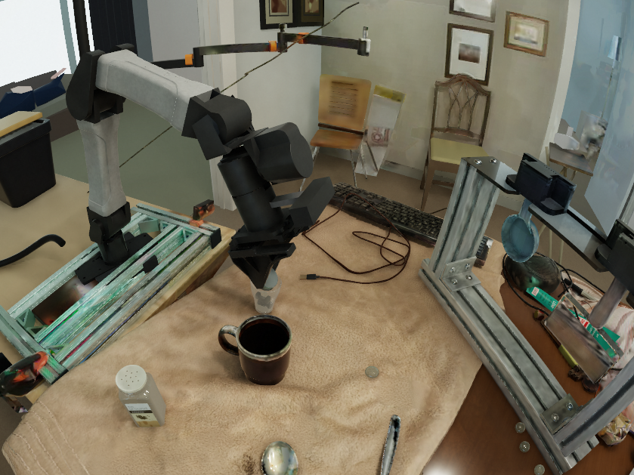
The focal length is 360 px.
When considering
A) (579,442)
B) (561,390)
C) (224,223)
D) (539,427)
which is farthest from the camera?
(224,223)

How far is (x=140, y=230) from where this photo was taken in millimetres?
814

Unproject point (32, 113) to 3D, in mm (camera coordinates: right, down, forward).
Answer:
(-982, -442, 905)

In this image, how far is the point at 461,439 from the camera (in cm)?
42.1

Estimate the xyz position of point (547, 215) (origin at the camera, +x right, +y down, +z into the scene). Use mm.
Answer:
(309, -27, 407)

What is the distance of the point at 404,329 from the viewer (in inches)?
23.07

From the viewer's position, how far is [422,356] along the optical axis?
1.768 feet

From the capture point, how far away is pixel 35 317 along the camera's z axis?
556 mm

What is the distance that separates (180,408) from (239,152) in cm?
36.0

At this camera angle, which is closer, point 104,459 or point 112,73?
point 104,459

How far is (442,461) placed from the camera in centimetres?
39.5

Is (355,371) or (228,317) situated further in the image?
(228,317)

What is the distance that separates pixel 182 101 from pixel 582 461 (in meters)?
0.780

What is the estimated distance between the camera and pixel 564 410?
40.3 centimetres

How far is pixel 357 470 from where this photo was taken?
380 mm

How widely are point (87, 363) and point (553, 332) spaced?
692 mm

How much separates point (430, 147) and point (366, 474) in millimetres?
2187
